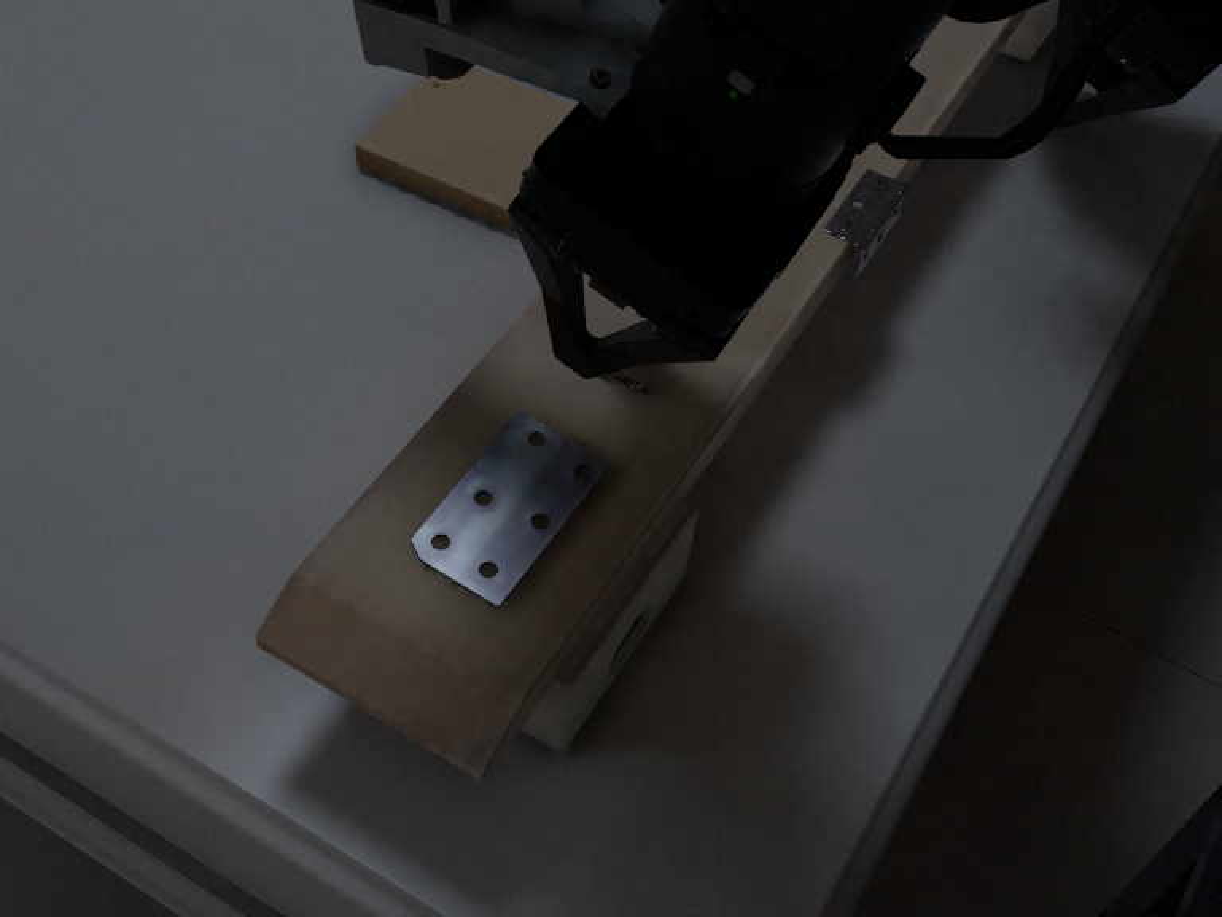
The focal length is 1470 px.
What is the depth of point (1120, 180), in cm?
65.9
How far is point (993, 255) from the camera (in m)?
0.62
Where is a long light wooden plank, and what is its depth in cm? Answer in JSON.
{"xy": [371, 593], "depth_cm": 43.0}
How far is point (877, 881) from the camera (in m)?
0.91
